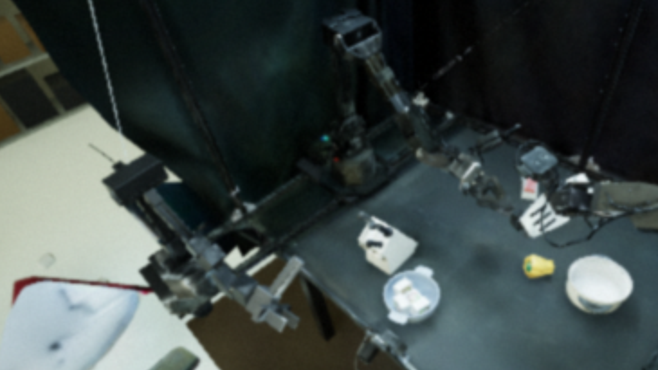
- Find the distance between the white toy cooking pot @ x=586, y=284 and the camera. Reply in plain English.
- About 881 mm from the camera.
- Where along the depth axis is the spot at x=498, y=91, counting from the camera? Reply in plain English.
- 1263 mm.
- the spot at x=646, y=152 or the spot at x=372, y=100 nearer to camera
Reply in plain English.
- The spot at x=646, y=152 is closer.
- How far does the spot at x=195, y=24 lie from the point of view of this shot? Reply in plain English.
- Close to 964 mm.
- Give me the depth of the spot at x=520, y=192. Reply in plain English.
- The camera is 1135 mm from the spot at x=520, y=192.
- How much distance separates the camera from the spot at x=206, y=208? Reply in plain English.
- 1245 mm, roughly.
